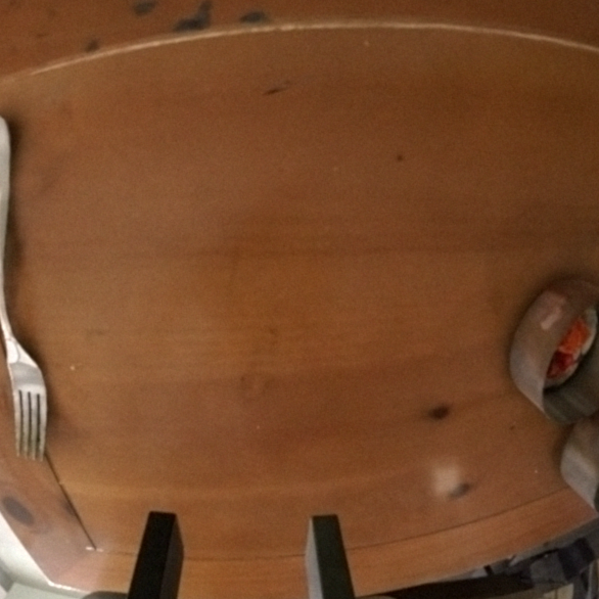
fingertip approach offset of the metal utensil located at column 0, row 137 - 4 inches
pixel column 393, row 112 gripper-relative location - 2 inches right, 5 inches up, 4 inches forward
end effector advance needed to reach the measuring cup located at column 595, row 370 - 3 inches
pixel column 90, row 63 gripper-relative location - 3 inches left, 6 inches up, 4 inches forward
